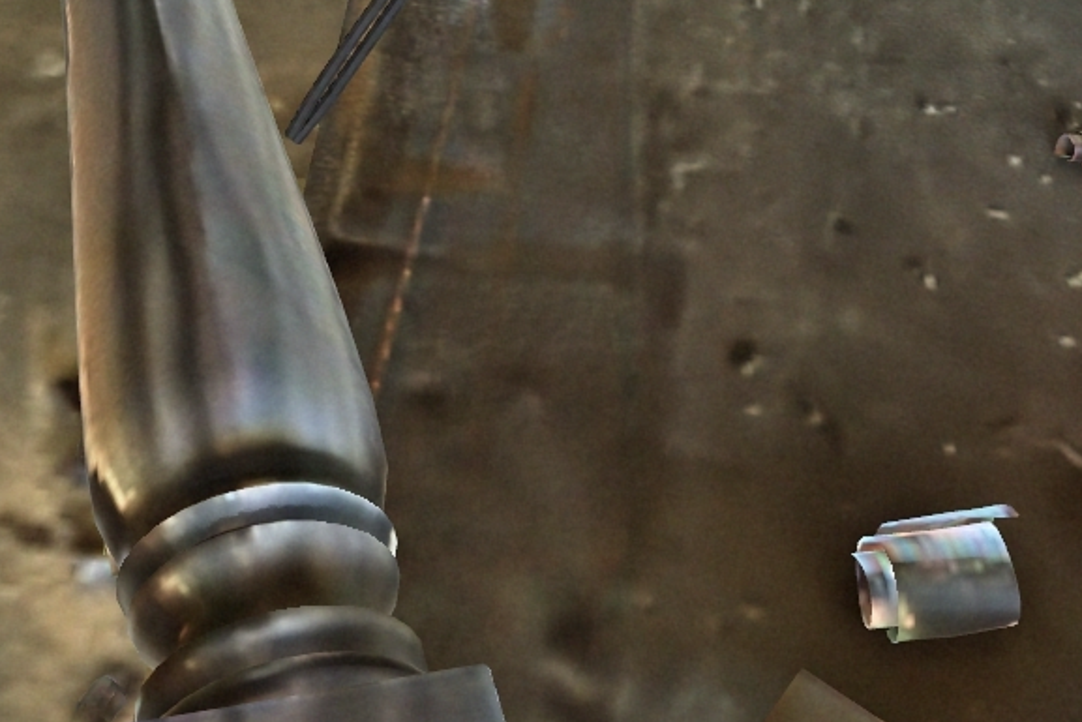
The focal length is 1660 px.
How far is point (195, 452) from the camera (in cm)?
28.3
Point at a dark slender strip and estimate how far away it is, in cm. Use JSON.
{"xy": [321, 105], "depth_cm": 32.4}
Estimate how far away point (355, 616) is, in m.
0.267
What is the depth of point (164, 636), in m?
0.278
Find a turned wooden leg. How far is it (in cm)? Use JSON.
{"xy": [203, 542], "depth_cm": 27.3}
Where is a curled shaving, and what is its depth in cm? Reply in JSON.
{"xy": [919, 567], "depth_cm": 33.1}
